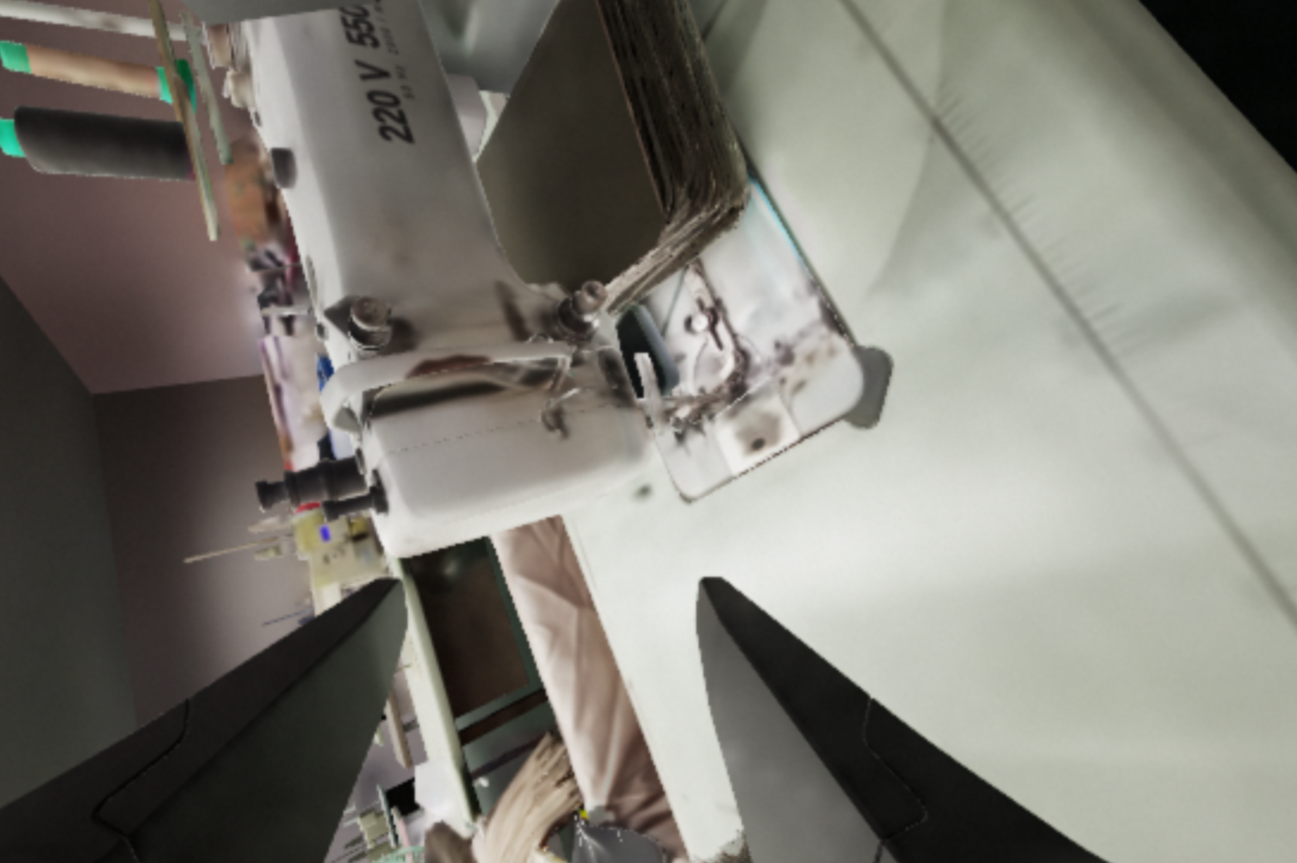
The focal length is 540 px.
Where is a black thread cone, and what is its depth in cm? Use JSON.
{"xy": [84, 146], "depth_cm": 43.1}
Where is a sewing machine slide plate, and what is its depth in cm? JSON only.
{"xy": [761, 427], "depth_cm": 33.4}
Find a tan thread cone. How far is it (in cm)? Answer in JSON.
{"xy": [110, 72], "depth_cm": 51.7}
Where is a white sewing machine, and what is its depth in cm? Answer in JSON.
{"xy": [406, 246], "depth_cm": 24.2}
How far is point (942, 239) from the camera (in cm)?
23.0
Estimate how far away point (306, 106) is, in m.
0.250
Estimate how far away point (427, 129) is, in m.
0.270
